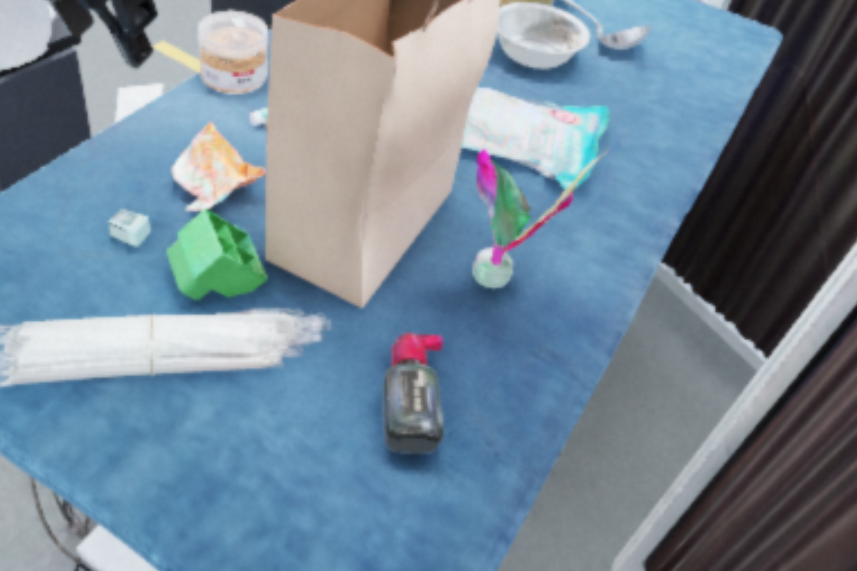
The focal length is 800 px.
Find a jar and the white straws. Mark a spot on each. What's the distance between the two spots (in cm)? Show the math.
Jar: at (239, 73), depth ≈ 94.7 cm
White straws: at (230, 331), depth ≈ 66.9 cm
Offset in the image plane ≈ 27.6 cm
Depth offset = 94.7 - 66.9 = 27.8 cm
Straight-line distance = √(offset in the image plane² + depth offset²) = √(27.6² + 27.8²) = 39.2 cm
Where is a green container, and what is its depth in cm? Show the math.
Pixel: (237, 268)
Edges: (195, 218), (229, 296)
Apparent size = √((229 - 195)² + (296 - 218)²) = 85 px
True size ≈ 7.9 cm
Distance = focal length · true size / apparent size = 800 · 7.9 / 85 = 74.4 cm
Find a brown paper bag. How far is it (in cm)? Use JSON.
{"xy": [358, 165], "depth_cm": 65.4}
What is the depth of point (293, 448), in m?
0.639
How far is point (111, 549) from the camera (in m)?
1.243
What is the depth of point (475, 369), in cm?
71.6
